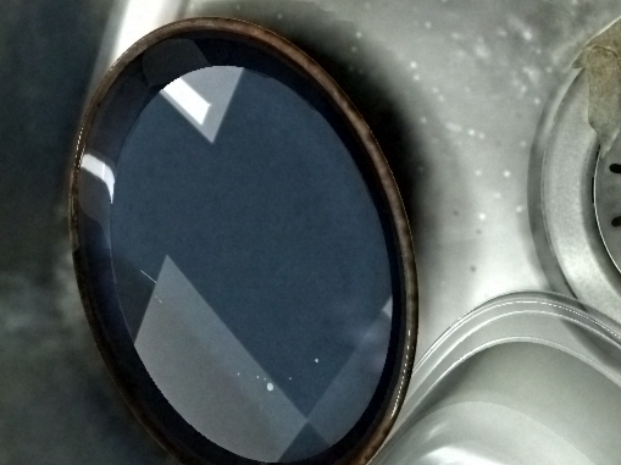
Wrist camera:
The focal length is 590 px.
<question>Given the dark blue plate at x=264, y=396 and pixel x=583, y=93, return the one farther from the camera.</question>
<answer>The dark blue plate at x=264, y=396.</answer>
<question>Estimate the true distance between the dark blue plate at x=264, y=396 and pixel x=486, y=255. Roughly is fine.</question>
<answer>12 centimeters.</answer>
<question>Can you tell how far pixel x=431, y=94 is from the camera? Roughly is fine.</question>
<answer>20 centimeters.</answer>
<question>Report the depth value at pixel x=595, y=281. Roughly is fine.</question>
<answer>18 centimeters.</answer>
<question>Depth check: which is nearer the camera, pixel x=528, y=183 or pixel x=586, y=4?</question>
<answer>Pixel x=586, y=4.</answer>
<question>How far is pixel x=531, y=43 from me, looking through this camera? Roughly is fine.</question>
<answer>18 centimeters.</answer>
<question>Pixel x=486, y=255 is how far from the camera? Roughly is fine.</question>
<answer>20 centimeters.</answer>
